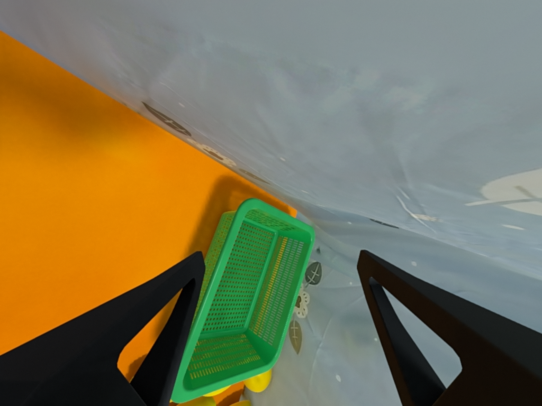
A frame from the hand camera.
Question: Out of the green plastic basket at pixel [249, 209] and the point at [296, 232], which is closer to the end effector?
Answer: Out of the green plastic basket at pixel [249, 209] and the point at [296, 232], the TCP is closer to the green plastic basket at pixel [249, 209].

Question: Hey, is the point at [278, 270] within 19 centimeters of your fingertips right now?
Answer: No.

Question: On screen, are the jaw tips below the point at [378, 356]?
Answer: No.

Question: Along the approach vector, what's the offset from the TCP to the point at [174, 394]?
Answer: The along-axis distance from the fingertips to the point at [174, 394] works out to 3.9 centimeters.

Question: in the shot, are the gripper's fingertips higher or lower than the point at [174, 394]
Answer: In the shot, the gripper's fingertips appear higher than the point at [174, 394].

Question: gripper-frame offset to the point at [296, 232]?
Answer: The hand-frame displacement from the fingertips to the point at [296, 232] is 5.6 centimeters right, 22.5 centimeters down and 33.7 centimeters forward.

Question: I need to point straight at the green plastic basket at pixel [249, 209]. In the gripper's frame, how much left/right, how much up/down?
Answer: Aligning the claw with the green plastic basket at pixel [249, 209] in the tool frame takes 4.8 centimeters left and 8.9 centimeters down.

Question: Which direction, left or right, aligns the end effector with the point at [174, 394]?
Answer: From the hand's current position, the point at [174, 394] is to the left.

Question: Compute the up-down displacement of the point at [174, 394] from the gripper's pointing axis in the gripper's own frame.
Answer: The vertical component of the point at [174, 394]'s offset from the gripper axis, in the wrist image, is 30.5 centimeters down.

